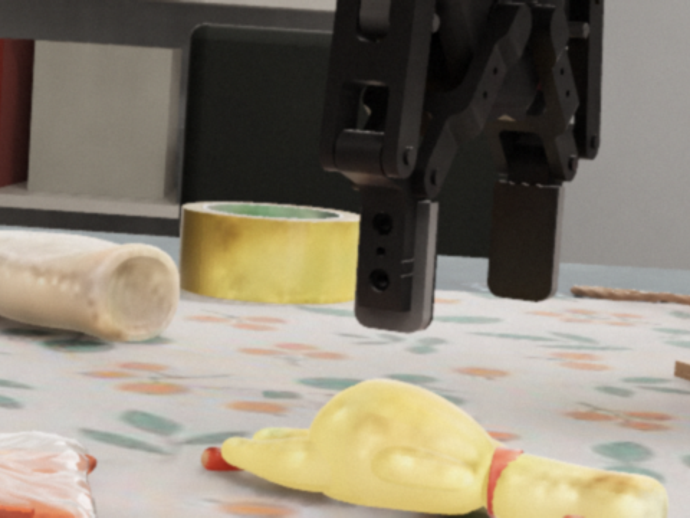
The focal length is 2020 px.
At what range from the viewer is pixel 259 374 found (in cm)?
83.8

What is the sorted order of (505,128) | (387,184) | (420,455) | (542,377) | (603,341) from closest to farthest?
(387,184) → (420,455) → (505,128) → (542,377) → (603,341)

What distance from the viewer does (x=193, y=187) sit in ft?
6.940

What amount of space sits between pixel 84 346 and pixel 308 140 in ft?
4.070

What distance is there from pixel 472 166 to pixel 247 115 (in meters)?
0.239

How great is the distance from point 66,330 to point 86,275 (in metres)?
0.048

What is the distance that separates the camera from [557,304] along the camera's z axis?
45.00 inches

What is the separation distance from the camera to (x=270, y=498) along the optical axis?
0.616 metres

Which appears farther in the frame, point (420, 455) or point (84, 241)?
point (84, 241)

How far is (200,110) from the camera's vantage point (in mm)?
2106

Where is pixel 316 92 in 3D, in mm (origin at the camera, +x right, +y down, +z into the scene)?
(-29, -172, 2103)

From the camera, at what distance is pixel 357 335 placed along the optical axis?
967 millimetres

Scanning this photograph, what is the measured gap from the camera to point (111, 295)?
89.2cm

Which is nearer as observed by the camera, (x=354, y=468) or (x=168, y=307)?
(x=354, y=468)

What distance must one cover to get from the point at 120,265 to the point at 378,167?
36.4 cm

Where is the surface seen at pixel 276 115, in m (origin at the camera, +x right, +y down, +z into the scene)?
(-0.071, -0.149, 2.106)

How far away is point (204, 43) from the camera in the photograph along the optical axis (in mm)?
2098

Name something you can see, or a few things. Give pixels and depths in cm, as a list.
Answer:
- beige cylinder (74,292): 88.5 cm
- yellow rubber chicken (457,472): 60.0 cm
- tape measure cord (603,294): 118.1 cm
